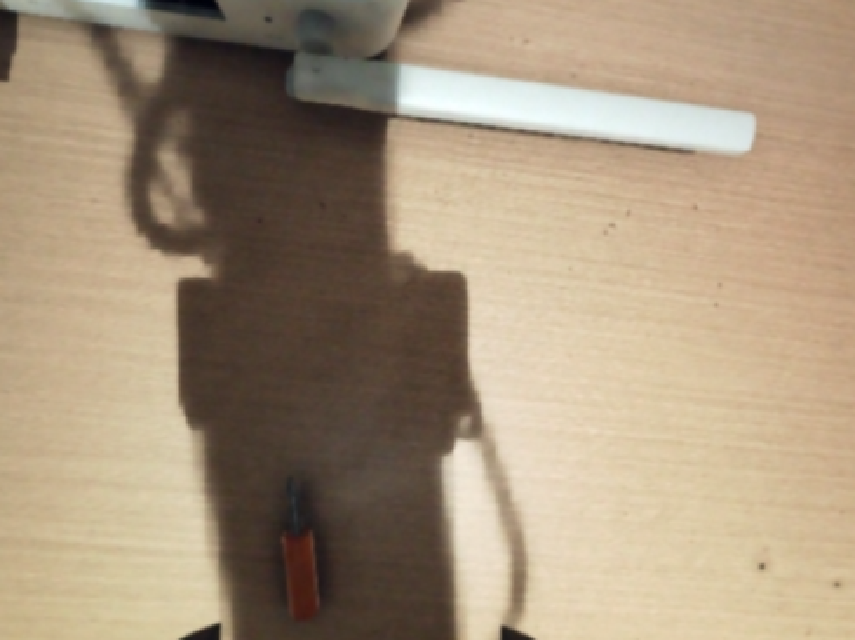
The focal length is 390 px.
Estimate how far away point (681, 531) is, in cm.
17.5
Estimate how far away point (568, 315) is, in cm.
16.4
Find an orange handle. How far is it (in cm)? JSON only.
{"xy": [302, 569], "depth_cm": 15.2}
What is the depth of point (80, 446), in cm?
15.5
